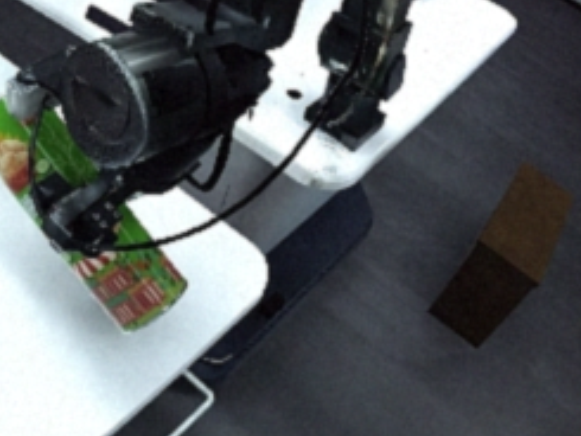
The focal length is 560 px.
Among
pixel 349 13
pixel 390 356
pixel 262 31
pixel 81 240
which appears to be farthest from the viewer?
pixel 390 356

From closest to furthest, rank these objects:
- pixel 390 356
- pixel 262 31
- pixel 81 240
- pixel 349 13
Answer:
pixel 262 31, pixel 81 240, pixel 349 13, pixel 390 356

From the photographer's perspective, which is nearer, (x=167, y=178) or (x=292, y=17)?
(x=292, y=17)

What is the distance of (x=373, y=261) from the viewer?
59.68 inches

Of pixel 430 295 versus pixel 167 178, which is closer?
pixel 167 178

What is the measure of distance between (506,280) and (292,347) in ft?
1.727

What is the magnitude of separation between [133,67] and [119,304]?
23.3cm

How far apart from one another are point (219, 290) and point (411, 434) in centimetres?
86.0

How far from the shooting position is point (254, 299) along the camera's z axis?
0.530m

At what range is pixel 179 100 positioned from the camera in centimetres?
23.8

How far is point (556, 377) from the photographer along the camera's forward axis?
1.395 metres

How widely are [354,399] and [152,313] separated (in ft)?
3.004

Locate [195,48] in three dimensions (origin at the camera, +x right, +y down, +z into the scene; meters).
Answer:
(-0.042, -0.077, 0.242)

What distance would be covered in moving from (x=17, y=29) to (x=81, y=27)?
1566mm

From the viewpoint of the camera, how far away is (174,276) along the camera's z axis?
1.391 feet

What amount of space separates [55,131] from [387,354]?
1102 mm

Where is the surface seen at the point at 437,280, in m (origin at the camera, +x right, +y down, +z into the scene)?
(0.417, 0.174, 1.527)

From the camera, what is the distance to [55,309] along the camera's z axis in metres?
0.465

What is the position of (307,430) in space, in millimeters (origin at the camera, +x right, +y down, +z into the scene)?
(45, 454, 1138)

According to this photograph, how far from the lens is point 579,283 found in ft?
5.513

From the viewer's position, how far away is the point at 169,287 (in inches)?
16.30

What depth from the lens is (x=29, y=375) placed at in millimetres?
416

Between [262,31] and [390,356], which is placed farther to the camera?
[390,356]
